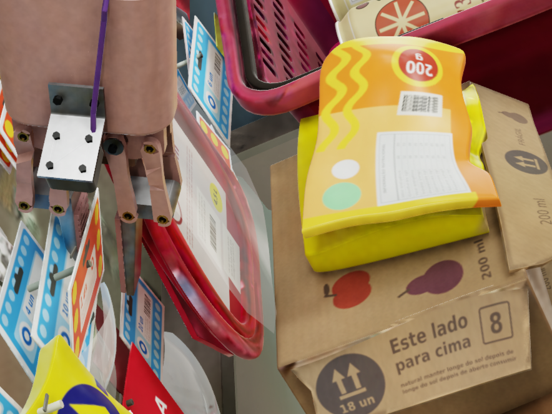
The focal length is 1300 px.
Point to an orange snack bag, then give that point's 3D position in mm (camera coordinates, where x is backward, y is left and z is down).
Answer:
(401, 142), at (-883, -85, -44)

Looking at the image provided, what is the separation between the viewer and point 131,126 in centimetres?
63.3

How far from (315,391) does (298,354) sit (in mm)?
27

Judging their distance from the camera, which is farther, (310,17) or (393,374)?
(310,17)

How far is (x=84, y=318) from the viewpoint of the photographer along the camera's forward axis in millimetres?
678

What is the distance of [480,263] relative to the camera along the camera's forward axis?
2.768ft

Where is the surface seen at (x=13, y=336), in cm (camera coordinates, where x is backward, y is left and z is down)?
(-64.7, 13.1, 6.5)

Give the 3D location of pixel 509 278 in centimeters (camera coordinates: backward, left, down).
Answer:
(-82.2, -14.6, 4.5)

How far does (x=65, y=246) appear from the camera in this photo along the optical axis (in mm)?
708

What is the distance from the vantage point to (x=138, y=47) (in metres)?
0.600

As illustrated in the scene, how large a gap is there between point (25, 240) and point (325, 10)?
24.59 inches

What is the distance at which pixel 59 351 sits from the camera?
2.023 ft

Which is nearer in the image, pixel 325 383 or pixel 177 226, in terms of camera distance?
pixel 177 226

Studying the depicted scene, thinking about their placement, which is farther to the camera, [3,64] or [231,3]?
[231,3]

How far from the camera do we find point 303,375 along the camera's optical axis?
33.40 inches

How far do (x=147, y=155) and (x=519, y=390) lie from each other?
0.350m

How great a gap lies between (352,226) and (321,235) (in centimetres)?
5.6

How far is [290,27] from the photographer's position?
3.910ft
